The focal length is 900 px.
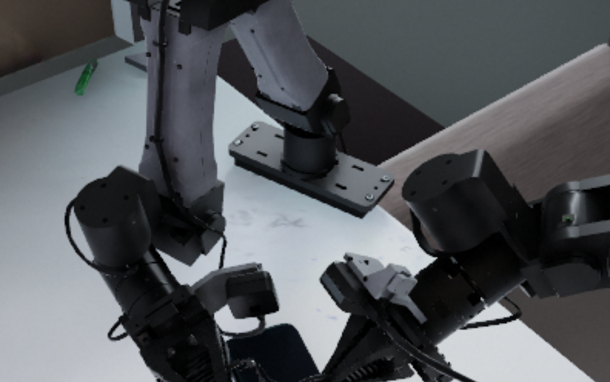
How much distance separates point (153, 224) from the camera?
0.798 m

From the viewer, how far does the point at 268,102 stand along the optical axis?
97.3cm

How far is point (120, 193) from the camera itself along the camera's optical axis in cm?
75.5

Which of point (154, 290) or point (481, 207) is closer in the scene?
point (481, 207)

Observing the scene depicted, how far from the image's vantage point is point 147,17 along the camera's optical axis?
734 mm

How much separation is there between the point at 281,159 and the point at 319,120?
103 millimetres

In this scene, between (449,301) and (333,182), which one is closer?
(449,301)

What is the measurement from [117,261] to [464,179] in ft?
0.984

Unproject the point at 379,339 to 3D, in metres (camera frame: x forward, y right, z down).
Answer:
(0.742, 0.060, 0.121)

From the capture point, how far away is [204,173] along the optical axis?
81.9cm

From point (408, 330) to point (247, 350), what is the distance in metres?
0.207

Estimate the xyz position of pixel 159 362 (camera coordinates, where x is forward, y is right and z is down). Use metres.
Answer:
(0.734, -0.120, 0.142)

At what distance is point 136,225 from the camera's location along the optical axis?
0.754 meters

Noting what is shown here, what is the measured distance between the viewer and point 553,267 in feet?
2.309

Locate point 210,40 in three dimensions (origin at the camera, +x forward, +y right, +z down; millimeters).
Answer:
(743, -79, -125)

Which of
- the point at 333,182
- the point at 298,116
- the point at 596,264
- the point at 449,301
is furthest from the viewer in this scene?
the point at 333,182

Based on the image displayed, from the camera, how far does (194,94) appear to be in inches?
30.16

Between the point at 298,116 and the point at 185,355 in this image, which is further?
the point at 298,116

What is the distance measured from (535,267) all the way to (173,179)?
1.037 feet

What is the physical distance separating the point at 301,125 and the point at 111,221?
31.2 centimetres

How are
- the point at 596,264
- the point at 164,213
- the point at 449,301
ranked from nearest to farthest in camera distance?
the point at 596,264, the point at 449,301, the point at 164,213

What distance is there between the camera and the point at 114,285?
2.613 ft

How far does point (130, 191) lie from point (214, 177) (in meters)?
0.106
